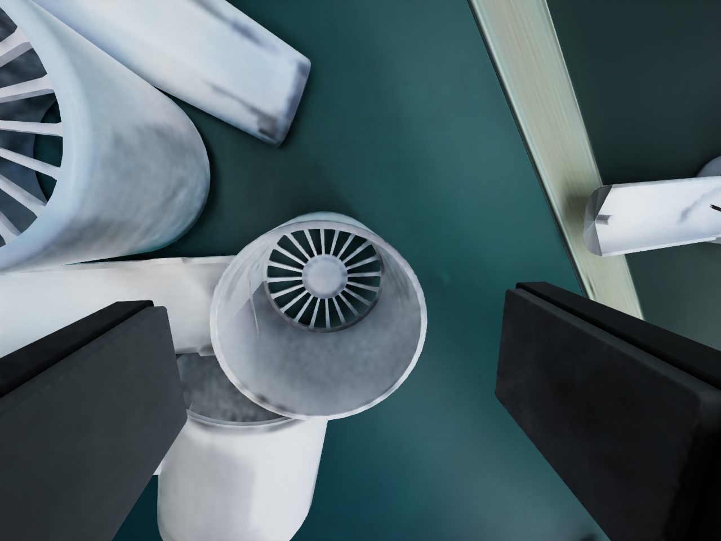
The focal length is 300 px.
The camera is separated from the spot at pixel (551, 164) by 15.6 centimetres.
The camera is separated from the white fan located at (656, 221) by 16.2 centimetres.
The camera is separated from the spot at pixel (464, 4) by 12.6 centimetres.
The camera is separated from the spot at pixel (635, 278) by 20.0 centimetres.
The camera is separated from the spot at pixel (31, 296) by 10.1 centimetres.
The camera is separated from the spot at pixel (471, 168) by 14.5 centimetres.
